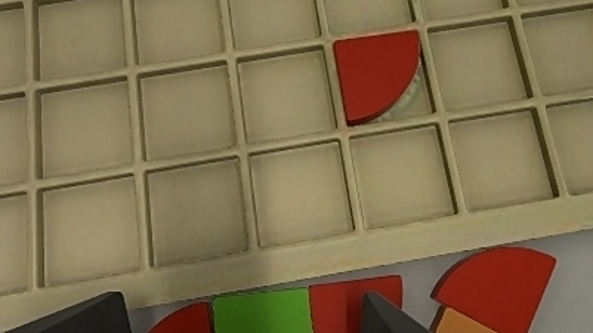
- For a two-finger grasp, how wide is the red quarter circle tile at (496, 302)? (Unit: cm) Tell me briefly.
- 2.2 cm or so.
- Estimate how far from the lens the red quarter circle tile at (496, 302) is. (Unit: cm) Tell me briefly.
- Maybe 9.7 cm.
